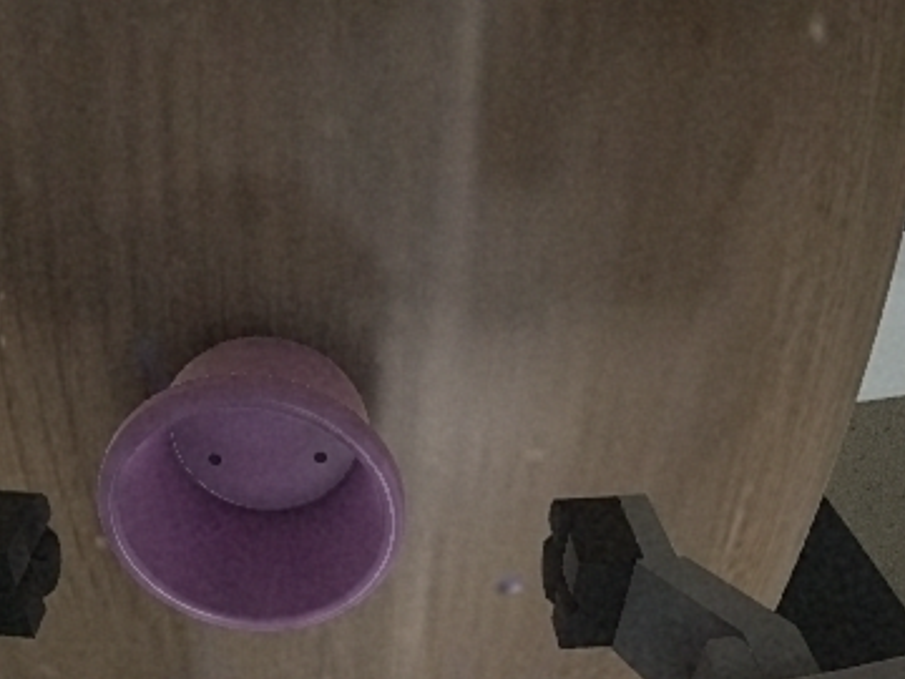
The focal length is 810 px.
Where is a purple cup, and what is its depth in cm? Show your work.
Position in the image: (187, 479)
Opposite edges: (181, 371), (317, 623)
Size in the image = sqrt((317 - 181)^2 + (623 - 371)^2) = 286 px
Actual size: about 5.9 cm
Depth = focal length * actual size / size in the image = 810 * 5.9 / 286 = 16.7 cm
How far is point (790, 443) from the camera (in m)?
0.18
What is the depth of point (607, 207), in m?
0.16
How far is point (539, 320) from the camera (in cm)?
17.0
